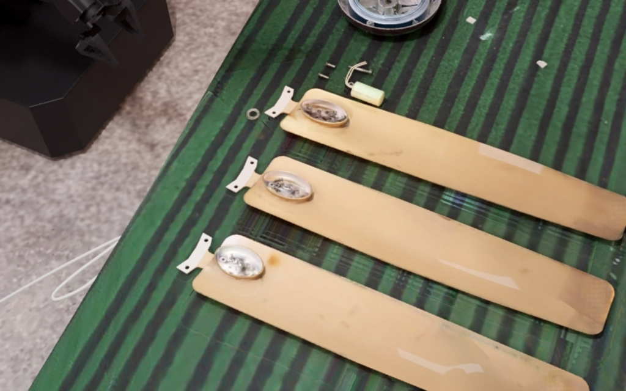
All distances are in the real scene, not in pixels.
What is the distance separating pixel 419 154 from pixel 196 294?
1.437 ft

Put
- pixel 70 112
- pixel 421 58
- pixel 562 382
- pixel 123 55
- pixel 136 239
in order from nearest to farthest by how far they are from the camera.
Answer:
pixel 562 382
pixel 136 239
pixel 421 58
pixel 70 112
pixel 123 55

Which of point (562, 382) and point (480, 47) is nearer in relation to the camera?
point (562, 382)

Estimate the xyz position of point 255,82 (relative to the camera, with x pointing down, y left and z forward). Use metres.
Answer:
(-0.204, 0.104, 1.506)

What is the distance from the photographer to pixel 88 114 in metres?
2.258

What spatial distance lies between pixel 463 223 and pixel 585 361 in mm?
277

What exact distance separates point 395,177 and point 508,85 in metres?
0.291

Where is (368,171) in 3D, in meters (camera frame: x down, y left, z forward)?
(-0.039, -0.093, 1.384)

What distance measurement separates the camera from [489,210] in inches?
52.48

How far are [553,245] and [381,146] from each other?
32.3cm

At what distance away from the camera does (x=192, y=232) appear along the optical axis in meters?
1.324

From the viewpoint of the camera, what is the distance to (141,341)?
1.217 metres

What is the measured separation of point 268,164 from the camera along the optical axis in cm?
139.8

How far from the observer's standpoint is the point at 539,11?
62.76 inches

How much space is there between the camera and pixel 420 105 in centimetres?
146.5

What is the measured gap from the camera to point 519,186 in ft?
4.434

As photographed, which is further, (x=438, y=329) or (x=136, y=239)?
(x=136, y=239)
